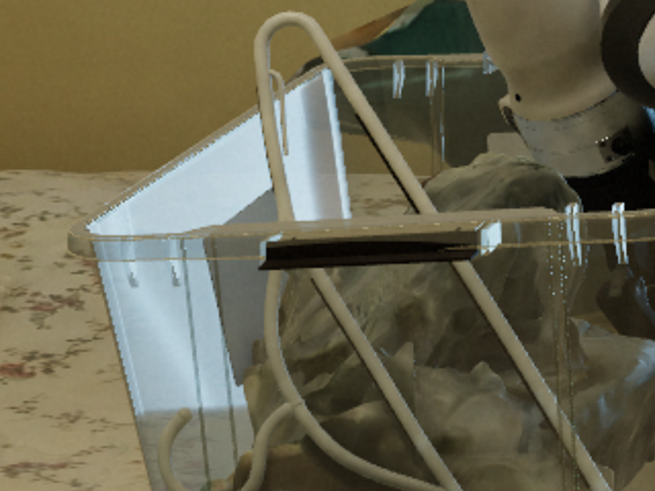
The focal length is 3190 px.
[INFO] spatial distance point <127, 473> to point <213, 58> (meters): 1.11
[INFO] farthest of point <215, 78> and the white hanger @ <367, 117>: point <215, 78>
[INFO] spatial distance point <123, 459> to the white hanger @ <367, 117> (meters): 0.43
